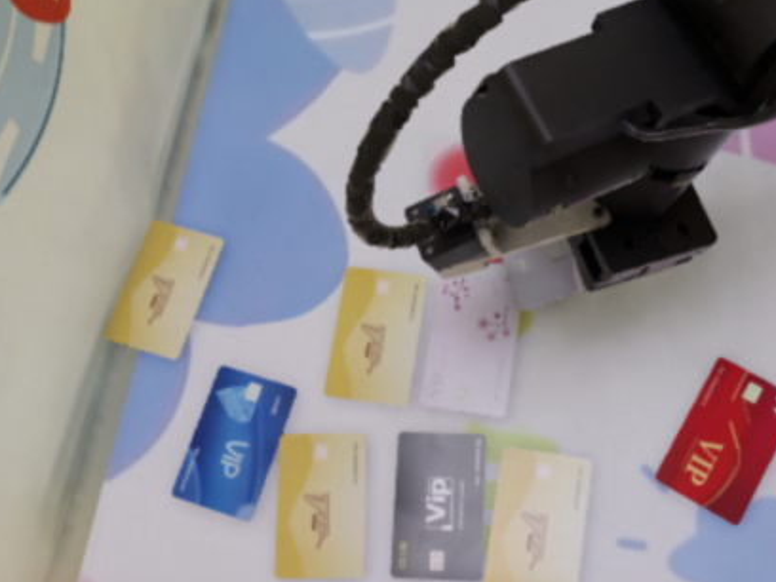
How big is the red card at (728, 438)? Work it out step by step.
Actual span ≈ 8.5 cm
Edges: (695, 501), (761, 378)
Apparent span = √((761 - 695)² + (501 - 378)²) = 140 px
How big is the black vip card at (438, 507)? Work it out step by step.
Actual span ≈ 8.5 cm
Edges: (436, 579), (441, 434)
Apparent span = √((441 - 436)² + (579 - 434)²) = 145 px
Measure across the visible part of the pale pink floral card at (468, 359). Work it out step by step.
Actual span ≈ 8.4 cm
Edges: (461, 410), (480, 279)
Apparent span = √((480 - 461)² + (410 - 279)²) = 132 px
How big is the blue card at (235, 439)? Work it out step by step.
Actual span ≈ 8.6 cm
Edges: (210, 509), (258, 376)
Apparent span = √((258 - 210)² + (509 - 376)²) = 141 px
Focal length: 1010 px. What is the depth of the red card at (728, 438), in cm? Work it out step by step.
Depth = focal length × actual span / apparent span = 1010 × 8.5 / 140 = 61.3 cm
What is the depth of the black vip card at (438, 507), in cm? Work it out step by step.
Depth = focal length × actual span / apparent span = 1010 × 8.5 / 145 = 59.2 cm
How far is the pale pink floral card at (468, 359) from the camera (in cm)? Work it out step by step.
Depth = focal length × actual span / apparent span = 1010 × 8.4 / 132 = 64.3 cm
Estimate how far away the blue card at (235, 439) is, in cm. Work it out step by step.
Depth = focal length × actual span / apparent span = 1010 × 8.6 / 141 = 61.6 cm
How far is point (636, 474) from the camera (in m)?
0.60
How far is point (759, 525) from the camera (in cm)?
58.8
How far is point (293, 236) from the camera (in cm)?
67.3
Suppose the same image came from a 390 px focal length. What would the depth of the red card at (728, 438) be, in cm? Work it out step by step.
Depth = focal length × actual span / apparent span = 390 × 8.5 / 140 = 23.7 cm
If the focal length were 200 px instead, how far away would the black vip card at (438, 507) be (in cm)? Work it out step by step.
Depth = focal length × actual span / apparent span = 200 × 8.5 / 145 = 11.7 cm
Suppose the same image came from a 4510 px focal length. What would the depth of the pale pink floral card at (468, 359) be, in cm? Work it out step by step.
Depth = focal length × actual span / apparent span = 4510 × 8.4 / 132 = 287.0 cm
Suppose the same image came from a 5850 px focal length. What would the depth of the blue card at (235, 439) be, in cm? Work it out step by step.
Depth = focal length × actual span / apparent span = 5850 × 8.6 / 141 = 356.8 cm
